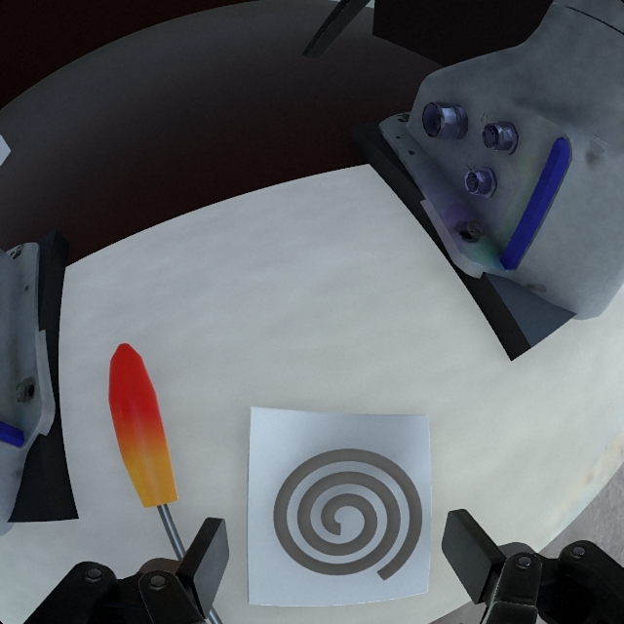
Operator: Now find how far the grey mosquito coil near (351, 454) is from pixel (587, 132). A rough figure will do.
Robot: ~16 centimeters.
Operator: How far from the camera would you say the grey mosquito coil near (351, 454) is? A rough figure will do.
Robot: ~11 centimeters.
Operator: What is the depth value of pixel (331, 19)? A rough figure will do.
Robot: ~7 centimeters.
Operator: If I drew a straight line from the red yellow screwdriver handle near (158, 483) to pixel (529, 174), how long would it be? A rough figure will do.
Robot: ~21 centimeters.
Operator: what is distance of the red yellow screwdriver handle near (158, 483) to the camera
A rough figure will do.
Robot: ~10 centimeters.
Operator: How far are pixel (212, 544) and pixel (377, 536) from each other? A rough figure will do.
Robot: ~6 centimeters.
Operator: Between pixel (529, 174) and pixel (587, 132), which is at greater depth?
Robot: Pixel (529, 174).
